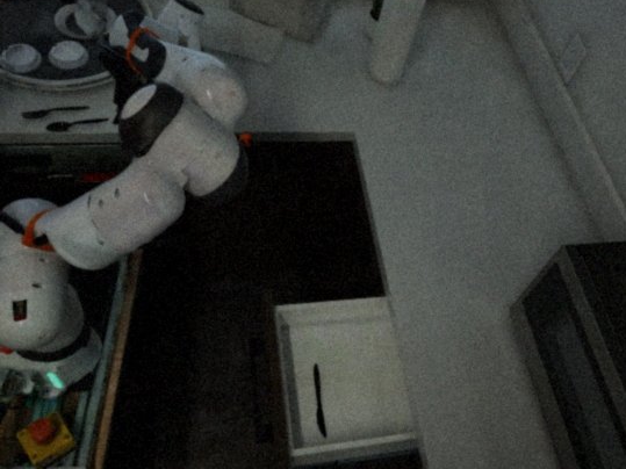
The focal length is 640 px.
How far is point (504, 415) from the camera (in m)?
1.294
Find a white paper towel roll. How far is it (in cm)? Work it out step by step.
Location: (404, 13)
Endpoints: (376, 27), (413, 37)
Size in the image = √((413 - 376)² + (37 - 27)²) = 38 px
Real size ≈ 10.5 cm
Depth = focal length · real size / size in the image = 640 · 10.5 / 38 = 176.8 cm
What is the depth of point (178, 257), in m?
2.041
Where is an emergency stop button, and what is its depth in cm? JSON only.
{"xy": [56, 438], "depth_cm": 112.7}
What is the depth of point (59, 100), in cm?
153.8
